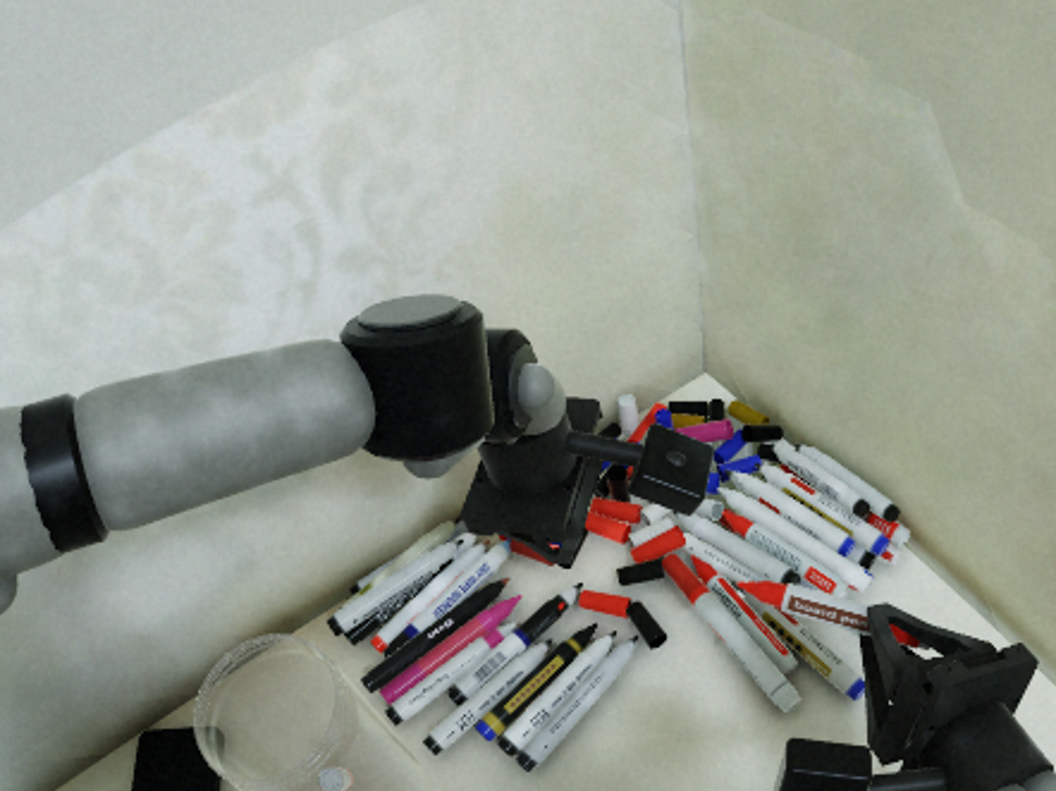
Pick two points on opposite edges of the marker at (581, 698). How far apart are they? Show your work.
Actual size ≈ 13.2 cm
Endpoints: (521, 766), (637, 637)
Size in pixels = √((637 - 521)² + (766 - 637)²) = 173 px
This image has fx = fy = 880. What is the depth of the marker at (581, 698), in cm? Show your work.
Depth = focal length × actual size / size in pixels = 880 × 13.2 / 173 = 67.1 cm
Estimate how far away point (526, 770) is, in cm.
61.7
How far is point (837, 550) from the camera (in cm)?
66.9
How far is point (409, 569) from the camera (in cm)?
69.4
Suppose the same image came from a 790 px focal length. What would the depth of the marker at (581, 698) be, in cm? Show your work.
Depth = focal length × actual size / size in pixels = 790 × 13.2 / 173 = 60.3 cm
